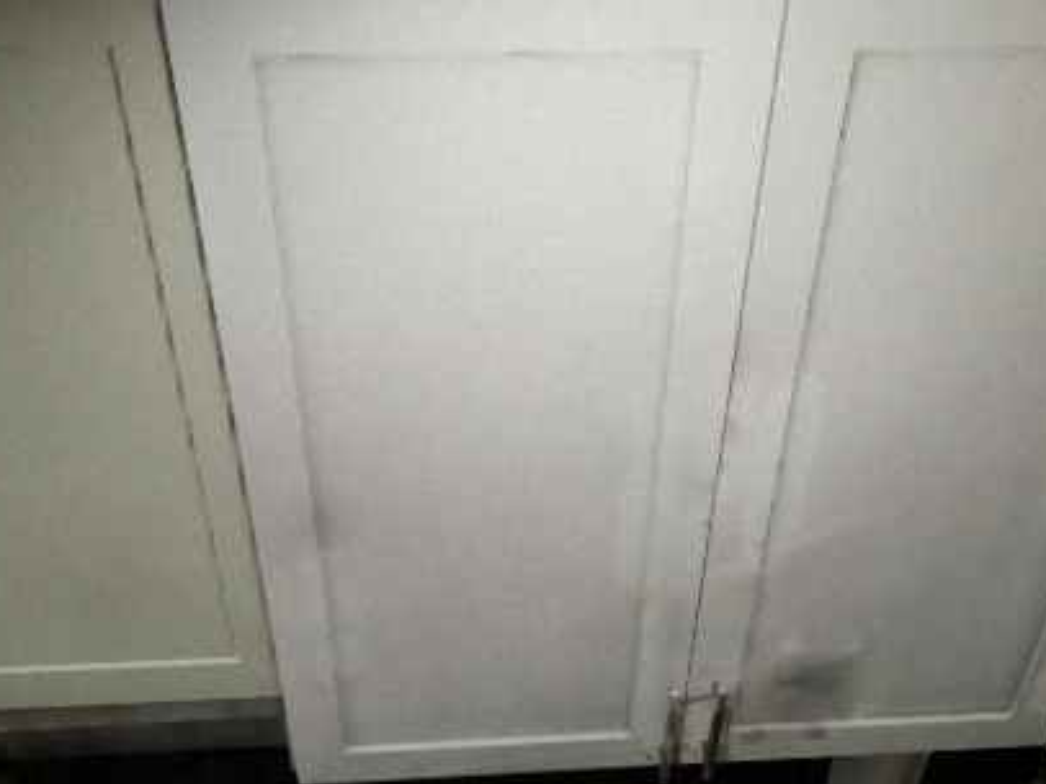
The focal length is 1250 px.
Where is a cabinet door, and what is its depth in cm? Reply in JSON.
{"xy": [537, 604], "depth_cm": 131.0}
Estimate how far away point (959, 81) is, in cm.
96.6
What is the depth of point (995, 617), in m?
1.380
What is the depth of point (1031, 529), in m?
1.294
